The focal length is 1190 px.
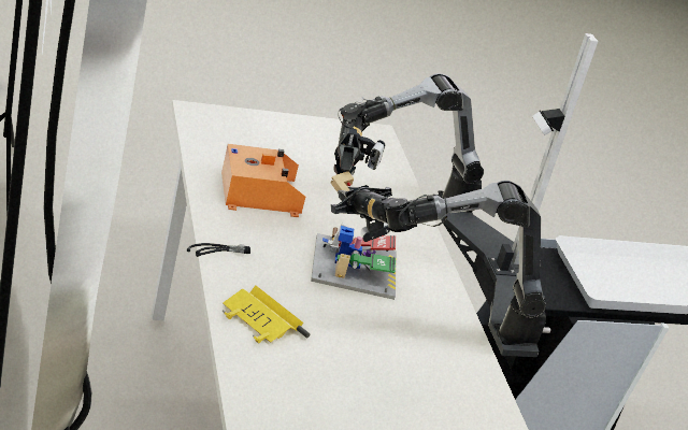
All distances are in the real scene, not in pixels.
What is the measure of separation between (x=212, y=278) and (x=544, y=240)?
104.4 cm

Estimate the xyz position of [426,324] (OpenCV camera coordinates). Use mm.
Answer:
(203, 269, 2949)

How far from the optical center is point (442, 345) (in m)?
2.891

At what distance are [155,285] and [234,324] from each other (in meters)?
1.341

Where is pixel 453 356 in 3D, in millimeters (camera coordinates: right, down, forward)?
(262, 339, 2866)

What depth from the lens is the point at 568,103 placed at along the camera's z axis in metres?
2.935

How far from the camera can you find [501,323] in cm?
298.3

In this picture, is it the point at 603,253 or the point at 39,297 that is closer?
the point at 603,253

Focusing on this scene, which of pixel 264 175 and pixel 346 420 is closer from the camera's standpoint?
pixel 346 420

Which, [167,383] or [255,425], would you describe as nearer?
[255,425]

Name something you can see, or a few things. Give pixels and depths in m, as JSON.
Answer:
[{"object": "hood", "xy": [266, 180], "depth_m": 3.155}, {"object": "yellow angled plate", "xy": [266, 317], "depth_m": 2.785}, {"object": "pillar", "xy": [345, 239], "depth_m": 3.015}]

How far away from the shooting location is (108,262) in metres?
4.099

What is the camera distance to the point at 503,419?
8.901 feet

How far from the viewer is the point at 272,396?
259.6 centimetres

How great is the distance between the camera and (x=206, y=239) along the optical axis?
9.947 ft

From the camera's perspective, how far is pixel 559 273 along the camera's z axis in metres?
3.286

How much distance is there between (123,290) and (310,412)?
61.74 inches

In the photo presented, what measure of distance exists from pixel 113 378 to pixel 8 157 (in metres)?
0.997
